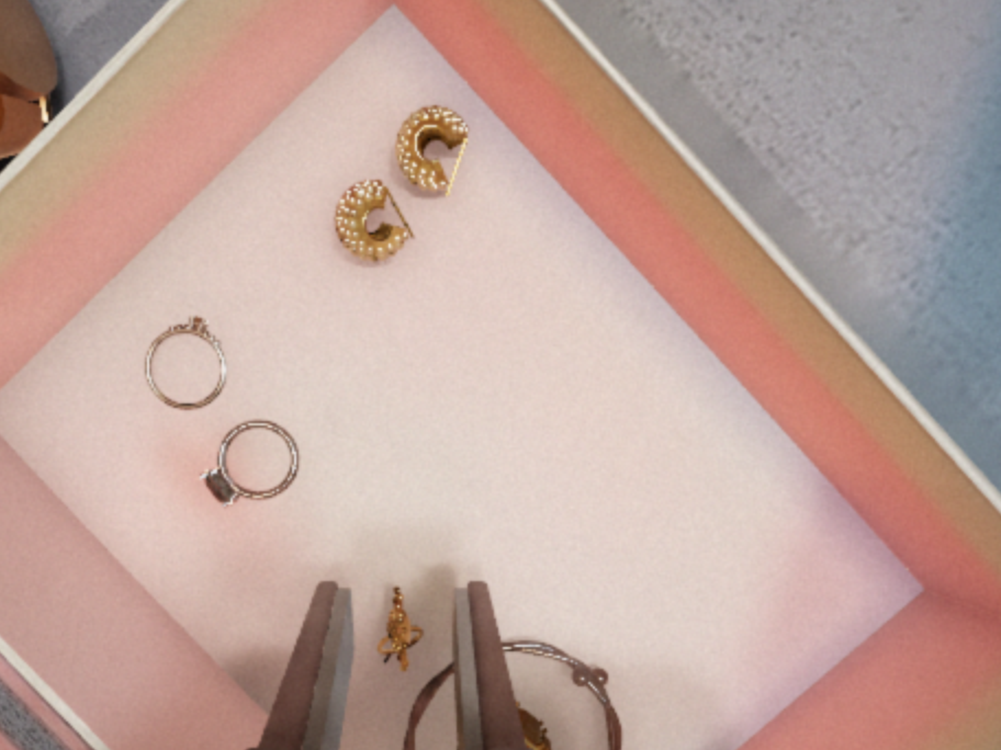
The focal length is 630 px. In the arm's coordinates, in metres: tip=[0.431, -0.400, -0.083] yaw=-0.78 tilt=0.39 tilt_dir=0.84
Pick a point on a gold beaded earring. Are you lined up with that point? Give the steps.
Gold beaded earring: pixel (350, 224)
Where the gripper would land: (403, 614)
Offset right in the picture ~ -0.012 m
Offset up in the picture ~ 0.089 m
Picture right, in the arm's axes = (cos(yaw), sin(yaw)) = (cos(-0.78), sin(-0.78)) = (0.711, -0.703)
Picture up, in the arm's axes = (-sin(yaw), cos(yaw)) = (0.703, 0.711)
Move = offset right * picture right + offset up * picture up = -0.012 * (0.711, -0.703) + 0.089 * (0.703, 0.711) = (0.054, 0.072) m
Target = tip + move = (0.431, -0.400) + (0.054, 0.072) = (0.485, -0.328) m
Length of the move = sqrt(0.054**2 + 0.072**2) = 0.090 m
Lined up (within 0.02 m)? 0.090 >= 0.02, so no
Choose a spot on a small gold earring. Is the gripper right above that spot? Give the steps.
Small gold earring: pixel (409, 132)
Where the gripper would land: (403, 614)
Offset right in the picture ~ 0.001 m
Offset up in the picture ~ 0.110 m
Picture right, in the arm's axes = (cos(yaw), sin(yaw)) = (cos(-0.78), sin(-0.78)) = (0.711, -0.703)
Picture up, in the arm's axes = (-sin(yaw), cos(yaw)) = (0.703, 0.711)
Move = offset right * picture right + offset up * picture up = 0.001 * (0.711, -0.703) + 0.110 * (0.703, 0.711) = (0.078, 0.078) m
Target = tip + move = (0.431, -0.400) + (0.078, 0.078) = (0.509, -0.322) m
Length of the move = sqrt(0.078**2 + 0.078**2) = 0.110 m
Lined up (within 0.02 m)? 0.110 >= 0.02, so no
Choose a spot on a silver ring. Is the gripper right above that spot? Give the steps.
Silver ring: pixel (220, 481)
Where the gripper would land: (403, 614)
Offset right in the picture ~ -0.045 m
Offset up in the picture ~ 0.030 m
Picture right, in the arm's axes = (cos(yaw), sin(yaw)) = (cos(-0.78), sin(-0.78)) = (0.711, -0.703)
Picture up, in the arm's axes = (-sin(yaw), cos(yaw)) = (0.703, 0.711)
Move = offset right * picture right + offset up * picture up = -0.045 * (0.711, -0.703) + 0.030 * (0.703, 0.711) = (-0.011, 0.053) m
Target = tip + move = (0.431, -0.400) + (-0.011, 0.053) = (0.420, -0.347) m
Length of the move = sqrt((-0.011)**2 + 0.053**2) = 0.054 m
Lined up (within 0.02 m)? 0.054 >= 0.02, so no
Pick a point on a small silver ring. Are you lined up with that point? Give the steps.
Small silver ring: pixel (194, 321)
Where the gripper would land: (403, 614)
Offset right in the picture ~ -0.052 m
Offset up in the picture ~ 0.070 m
Picture right, in the arm's axes = (cos(yaw), sin(yaw)) = (cos(-0.78), sin(-0.78)) = (0.711, -0.703)
Picture up, in the arm's axes = (-sin(yaw), cos(yaw)) = (0.703, 0.711)
Move = offset right * picture right + offset up * picture up = -0.052 * (0.711, -0.703) + 0.070 * (0.703, 0.711) = (0.012, 0.086) m
Target = tip + move = (0.431, -0.400) + (0.012, 0.086) = (0.443, -0.314) m
Length of the move = sqrt(0.012**2 + 0.086**2) = 0.087 m
Lined up (within 0.02 m)? 0.087 >= 0.02, so no
